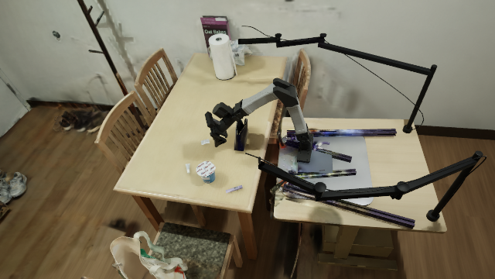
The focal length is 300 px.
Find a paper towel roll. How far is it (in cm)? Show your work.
Location: (223, 66)
Opposite edges: (218, 34), (227, 79)
Size in pixels = sqrt((227 - 218)**2 + (79 - 34)**2) = 46 px
Real size ~ 30.6 cm
Depth = focal length * real size / size in pixels = 300 * 30.6 / 46 = 199.6 cm
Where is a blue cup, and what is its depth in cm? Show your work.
Location: (206, 168)
Opposite edges: (206, 161), (206, 182)
Size in pixels = 182 - 161 = 21 px
Real size ~ 11.1 cm
Depth = focal length * real size / size in pixels = 300 * 11.1 / 21 = 158.6 cm
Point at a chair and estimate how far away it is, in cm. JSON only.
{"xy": [148, 104], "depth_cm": 218.2}
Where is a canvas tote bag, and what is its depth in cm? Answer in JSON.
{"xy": [138, 263], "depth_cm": 158.6}
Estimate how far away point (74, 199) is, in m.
2.538
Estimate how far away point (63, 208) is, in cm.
248.6
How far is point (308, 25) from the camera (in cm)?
212.2
